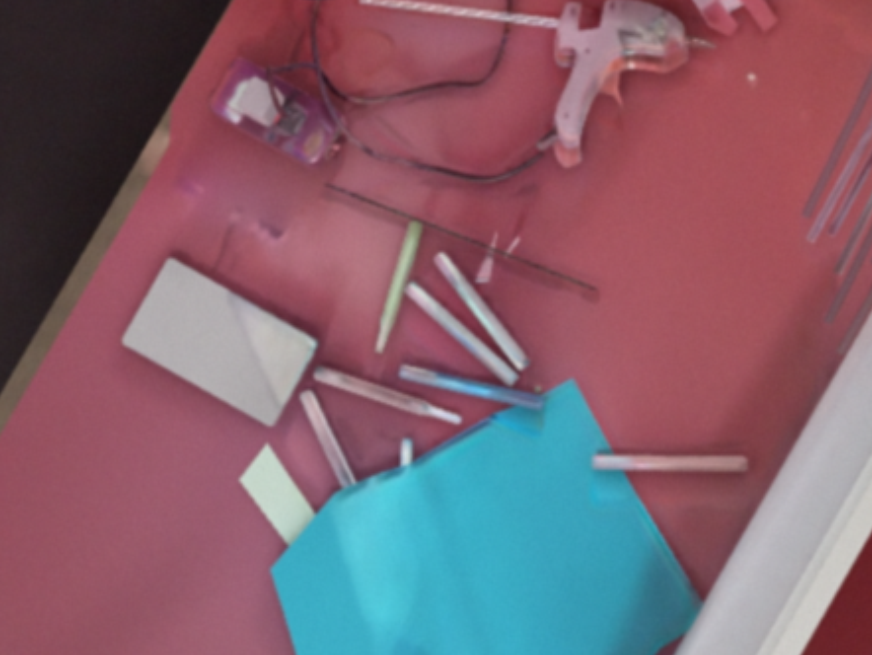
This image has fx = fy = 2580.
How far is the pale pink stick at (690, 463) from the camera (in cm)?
209.7
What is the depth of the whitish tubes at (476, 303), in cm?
214.4
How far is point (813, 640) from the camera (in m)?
2.096
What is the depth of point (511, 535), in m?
2.117
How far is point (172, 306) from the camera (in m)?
2.142
